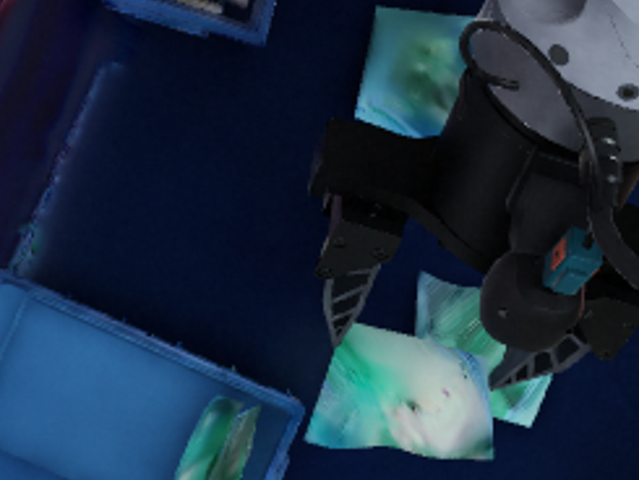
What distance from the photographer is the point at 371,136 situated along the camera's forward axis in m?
0.560

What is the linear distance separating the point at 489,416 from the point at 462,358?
2.5 cm

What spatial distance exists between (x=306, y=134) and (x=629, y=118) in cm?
28.7

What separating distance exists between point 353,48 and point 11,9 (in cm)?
16.2

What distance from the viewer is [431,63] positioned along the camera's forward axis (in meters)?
0.750

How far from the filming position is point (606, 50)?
46.3 centimetres

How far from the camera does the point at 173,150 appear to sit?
0.746 meters

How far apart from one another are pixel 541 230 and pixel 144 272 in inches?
11.13

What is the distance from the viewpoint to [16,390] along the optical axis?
733mm

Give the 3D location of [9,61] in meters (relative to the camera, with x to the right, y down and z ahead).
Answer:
(-0.145, -0.083, 0.741)

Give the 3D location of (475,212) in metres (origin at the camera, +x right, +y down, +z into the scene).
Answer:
(0.052, -0.009, 0.533)

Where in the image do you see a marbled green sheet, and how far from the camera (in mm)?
(376, 395), 617 mm

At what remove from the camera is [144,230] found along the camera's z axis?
0.744m

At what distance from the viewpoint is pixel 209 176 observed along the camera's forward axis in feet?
2.453

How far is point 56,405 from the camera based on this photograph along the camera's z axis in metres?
0.734
